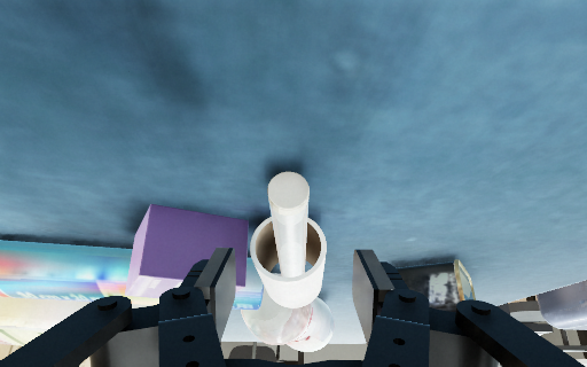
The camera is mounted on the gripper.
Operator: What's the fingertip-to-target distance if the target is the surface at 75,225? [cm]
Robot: 20.5
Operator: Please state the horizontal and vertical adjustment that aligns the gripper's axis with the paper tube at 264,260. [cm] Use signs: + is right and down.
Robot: [-2.3, 5.0]
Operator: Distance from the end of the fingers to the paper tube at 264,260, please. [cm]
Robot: 14.6
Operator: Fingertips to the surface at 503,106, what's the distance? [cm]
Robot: 10.7
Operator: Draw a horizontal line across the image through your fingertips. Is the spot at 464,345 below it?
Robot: yes
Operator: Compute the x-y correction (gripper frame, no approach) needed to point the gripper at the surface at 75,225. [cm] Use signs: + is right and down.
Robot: [-15.8, 2.0]
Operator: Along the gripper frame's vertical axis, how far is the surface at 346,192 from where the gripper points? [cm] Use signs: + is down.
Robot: -1.5
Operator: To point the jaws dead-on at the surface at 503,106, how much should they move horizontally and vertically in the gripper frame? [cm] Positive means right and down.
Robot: [8.3, -6.5]
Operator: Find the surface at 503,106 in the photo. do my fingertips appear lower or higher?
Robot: lower
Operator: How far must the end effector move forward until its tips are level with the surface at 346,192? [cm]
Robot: 8.2
